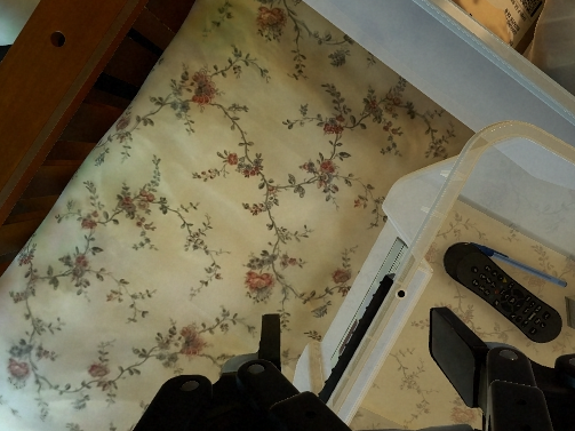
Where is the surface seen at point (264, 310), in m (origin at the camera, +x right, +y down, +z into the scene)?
(-0.029, 0.127, 0.527)

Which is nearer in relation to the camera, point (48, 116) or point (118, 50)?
point (48, 116)

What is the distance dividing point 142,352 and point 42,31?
1.257ft

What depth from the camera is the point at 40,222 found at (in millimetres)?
588

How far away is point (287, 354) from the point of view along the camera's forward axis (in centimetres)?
54.4

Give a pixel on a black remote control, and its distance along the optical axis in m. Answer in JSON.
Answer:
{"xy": [534, 318], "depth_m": 0.513}

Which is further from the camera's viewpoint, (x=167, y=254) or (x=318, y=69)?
(x=167, y=254)

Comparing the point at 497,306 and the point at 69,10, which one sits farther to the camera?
the point at 497,306

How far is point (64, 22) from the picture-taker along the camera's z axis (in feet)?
1.24

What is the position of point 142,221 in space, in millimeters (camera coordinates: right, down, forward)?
(-184, 7, 511)

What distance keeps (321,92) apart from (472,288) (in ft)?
1.06

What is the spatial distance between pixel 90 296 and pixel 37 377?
0.14m

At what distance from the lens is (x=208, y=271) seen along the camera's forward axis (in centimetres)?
51.6

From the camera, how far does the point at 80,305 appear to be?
0.52m

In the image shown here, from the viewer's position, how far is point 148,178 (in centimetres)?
51.0

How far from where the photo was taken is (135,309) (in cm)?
51.6

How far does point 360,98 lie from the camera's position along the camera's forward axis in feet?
1.59

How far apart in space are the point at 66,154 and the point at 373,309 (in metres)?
1.33
